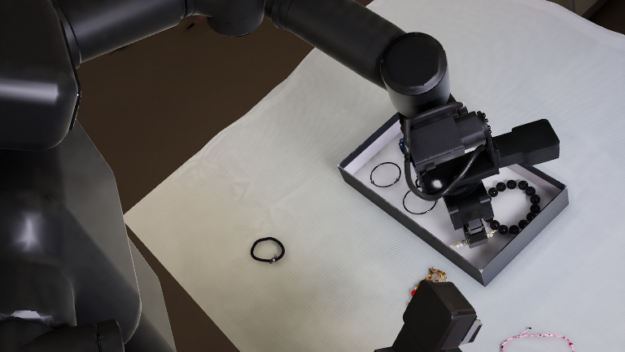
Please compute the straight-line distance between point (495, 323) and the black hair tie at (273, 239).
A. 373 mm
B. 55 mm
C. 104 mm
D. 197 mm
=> A
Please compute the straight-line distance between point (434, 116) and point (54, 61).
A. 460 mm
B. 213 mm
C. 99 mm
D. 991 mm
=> A
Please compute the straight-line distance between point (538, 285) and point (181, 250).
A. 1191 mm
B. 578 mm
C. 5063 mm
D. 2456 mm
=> B
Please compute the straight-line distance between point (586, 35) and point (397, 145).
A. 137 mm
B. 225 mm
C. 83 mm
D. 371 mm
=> D
